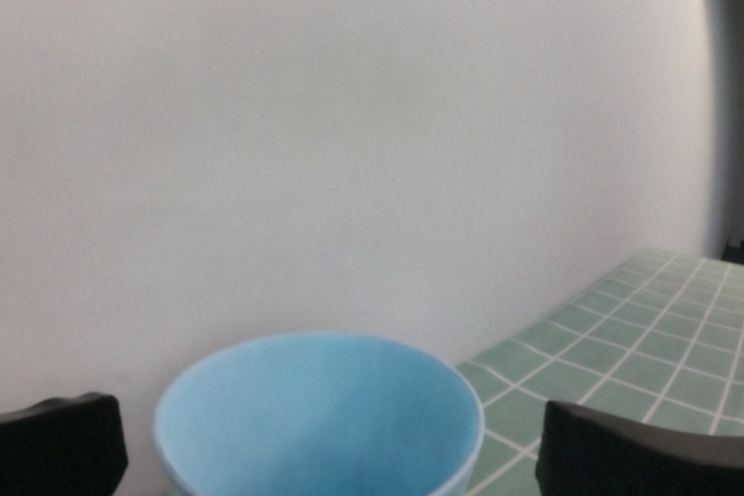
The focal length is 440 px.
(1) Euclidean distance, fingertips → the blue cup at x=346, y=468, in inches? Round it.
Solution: My estimate: 2 inches.
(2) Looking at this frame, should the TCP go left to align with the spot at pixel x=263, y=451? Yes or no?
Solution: Yes.
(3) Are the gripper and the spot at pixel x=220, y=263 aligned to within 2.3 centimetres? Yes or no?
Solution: No.
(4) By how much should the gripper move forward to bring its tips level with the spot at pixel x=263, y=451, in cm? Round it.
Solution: About 3 centimetres, forward only.
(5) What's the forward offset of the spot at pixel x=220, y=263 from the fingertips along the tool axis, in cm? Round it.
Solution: Approx. 6 centimetres.
